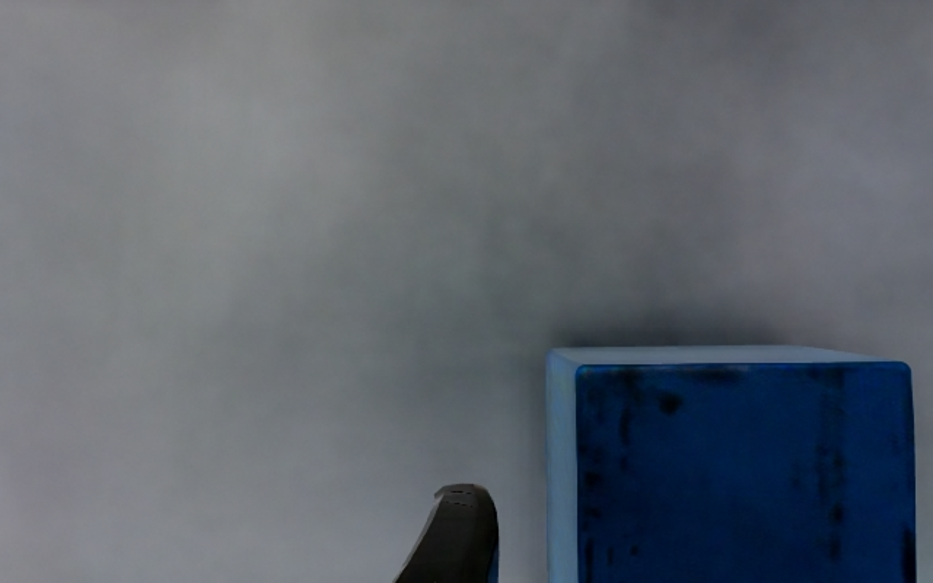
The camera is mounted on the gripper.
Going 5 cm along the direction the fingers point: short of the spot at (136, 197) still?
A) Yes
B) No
A
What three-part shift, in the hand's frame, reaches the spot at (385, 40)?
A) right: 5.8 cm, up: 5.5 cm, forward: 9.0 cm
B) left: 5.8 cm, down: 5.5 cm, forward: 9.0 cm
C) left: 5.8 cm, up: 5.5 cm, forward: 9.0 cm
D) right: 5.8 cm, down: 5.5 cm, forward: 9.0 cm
C
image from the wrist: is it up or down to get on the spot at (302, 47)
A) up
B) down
A
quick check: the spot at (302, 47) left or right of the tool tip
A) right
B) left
B
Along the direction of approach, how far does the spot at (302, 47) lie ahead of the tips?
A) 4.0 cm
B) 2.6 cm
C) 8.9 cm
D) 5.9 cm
C
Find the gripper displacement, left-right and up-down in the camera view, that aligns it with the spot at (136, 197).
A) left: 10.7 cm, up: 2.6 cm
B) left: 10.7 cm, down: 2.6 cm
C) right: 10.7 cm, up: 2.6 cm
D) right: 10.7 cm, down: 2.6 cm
A
